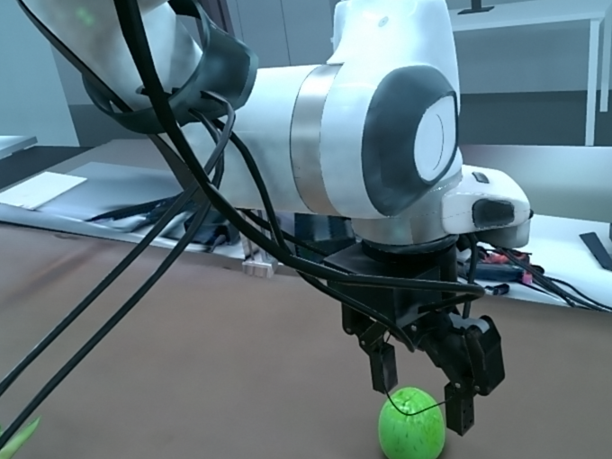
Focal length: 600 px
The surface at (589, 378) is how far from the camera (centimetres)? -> Around 77.9 cm
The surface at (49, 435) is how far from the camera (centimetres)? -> Around 79.6 cm
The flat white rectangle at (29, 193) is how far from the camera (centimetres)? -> Around 182.0 cm
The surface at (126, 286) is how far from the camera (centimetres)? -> Around 116.4 cm
